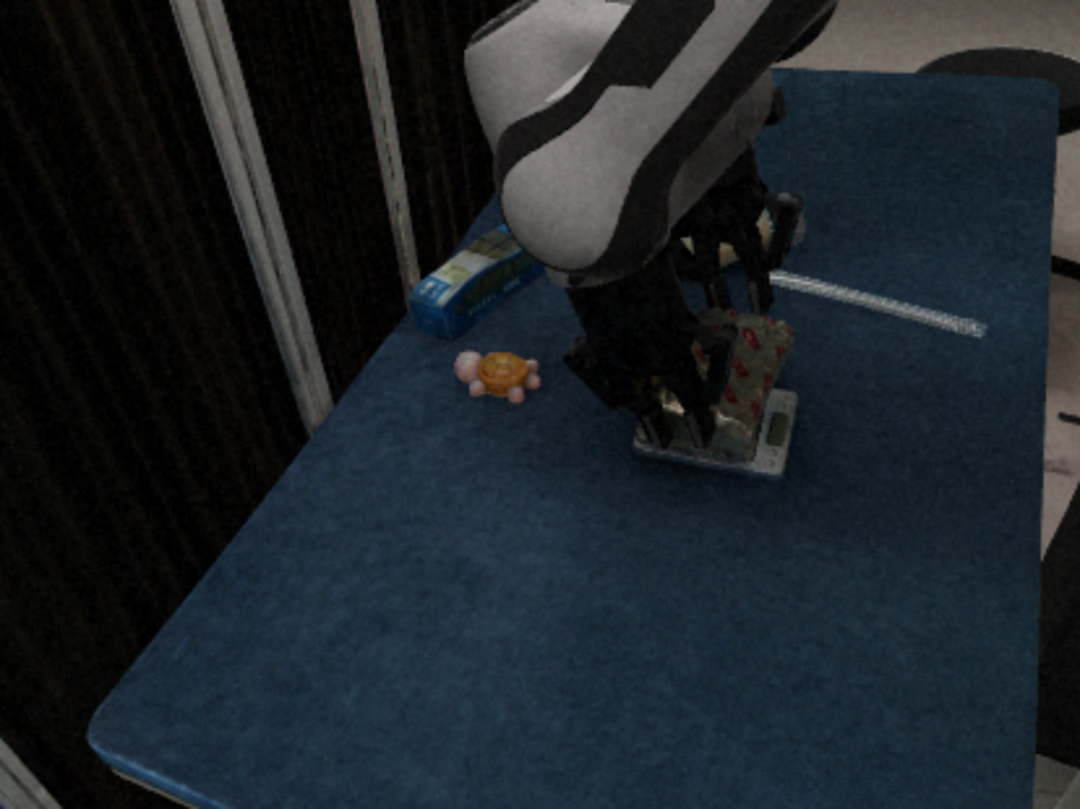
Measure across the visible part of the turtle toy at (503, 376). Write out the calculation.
Actual size ~ 8.4 cm
Opposite edges: (453, 367), (539, 383)
Size in pixels = sqrt((539 - 453)**2 + (383 - 367)**2) = 87 px
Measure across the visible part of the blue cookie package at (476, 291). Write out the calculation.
Actual size ~ 6.8 cm
Opposite edges: (451, 258), (490, 310)
Size in pixels = sqrt((490 - 451)**2 + (310 - 258)**2) = 65 px
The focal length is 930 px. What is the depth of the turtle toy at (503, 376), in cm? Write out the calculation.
Distance from the camera = focal length * actual size / size in pixels = 930 * 8.4 / 87 = 89.8 cm
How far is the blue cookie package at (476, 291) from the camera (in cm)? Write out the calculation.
Distance from the camera = focal length * actual size / size in pixels = 930 * 6.8 / 65 = 97.3 cm
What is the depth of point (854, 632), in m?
0.649
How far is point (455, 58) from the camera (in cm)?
133.3
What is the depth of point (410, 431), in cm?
86.5
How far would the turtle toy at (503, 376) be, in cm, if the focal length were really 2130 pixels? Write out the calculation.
Distance from the camera = focal length * actual size / size in pixels = 2130 * 8.4 / 87 = 205.7 cm
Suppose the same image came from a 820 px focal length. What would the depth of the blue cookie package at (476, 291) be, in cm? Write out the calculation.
Distance from the camera = focal length * actual size / size in pixels = 820 * 6.8 / 65 = 85.8 cm
